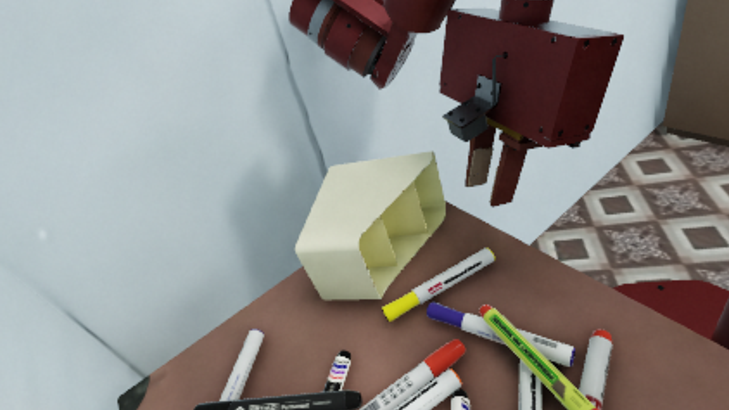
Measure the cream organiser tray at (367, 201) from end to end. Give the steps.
Real size ≈ 16.2 cm
Edge pixels: (360, 161), (381, 298)
Size in the image = √((381 − 360)² + (298 − 161)²) = 139 px
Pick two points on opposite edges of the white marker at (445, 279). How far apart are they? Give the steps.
Real size ≈ 9.2 cm
Edge pixels: (416, 297), (492, 253)
Size in the image = √((492 − 416)² + (297 − 253)²) = 88 px
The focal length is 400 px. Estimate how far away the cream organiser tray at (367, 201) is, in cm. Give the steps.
Depth = focal length × real size ÷ size in the image = 400 × 16.2 ÷ 139 = 46.6 cm
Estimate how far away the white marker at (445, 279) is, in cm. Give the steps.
Depth = focal length × real size ÷ size in the image = 400 × 9.2 ÷ 88 = 41.8 cm
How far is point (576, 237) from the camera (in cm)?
139.1
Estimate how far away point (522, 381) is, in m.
0.32
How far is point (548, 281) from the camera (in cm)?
39.7
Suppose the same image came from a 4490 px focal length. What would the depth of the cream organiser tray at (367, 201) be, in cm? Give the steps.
Depth = focal length × real size ÷ size in the image = 4490 × 16.2 ÷ 139 = 523.3 cm
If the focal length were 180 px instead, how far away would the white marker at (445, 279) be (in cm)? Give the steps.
Depth = focal length × real size ÷ size in the image = 180 × 9.2 ÷ 88 = 18.8 cm
